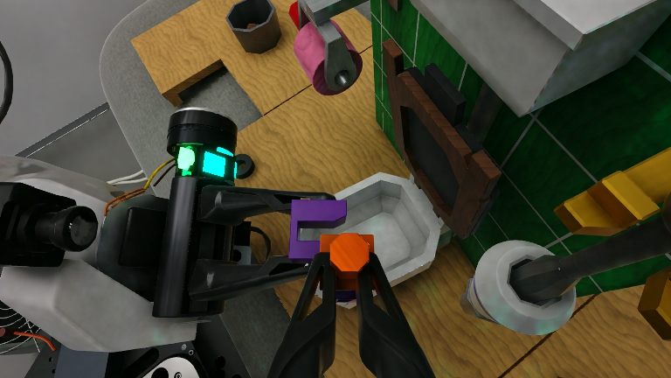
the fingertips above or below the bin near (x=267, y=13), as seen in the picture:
below
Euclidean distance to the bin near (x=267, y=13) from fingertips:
374mm
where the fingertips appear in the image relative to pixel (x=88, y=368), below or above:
above
